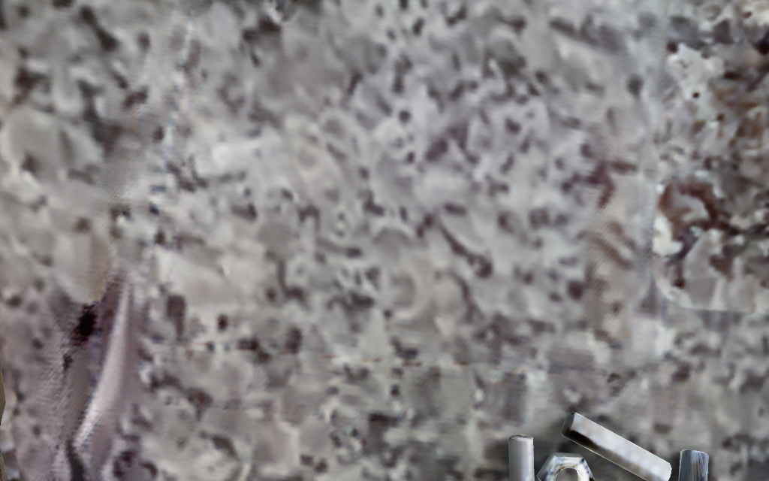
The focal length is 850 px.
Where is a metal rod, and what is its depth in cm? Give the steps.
Location: (599, 437)
Opposite edges: (564, 421), (669, 477)
Size in the image = sqrt((669 - 564)^2 + (477 - 421)^2) = 119 px
Real size: about 3.1 cm
Depth = focal length * real size / size in the image = 850 * 3.1 / 119 = 22.1 cm
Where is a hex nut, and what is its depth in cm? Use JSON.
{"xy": [553, 466], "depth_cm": 22.5}
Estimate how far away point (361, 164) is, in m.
0.232
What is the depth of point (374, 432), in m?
0.230
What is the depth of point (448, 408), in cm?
23.1
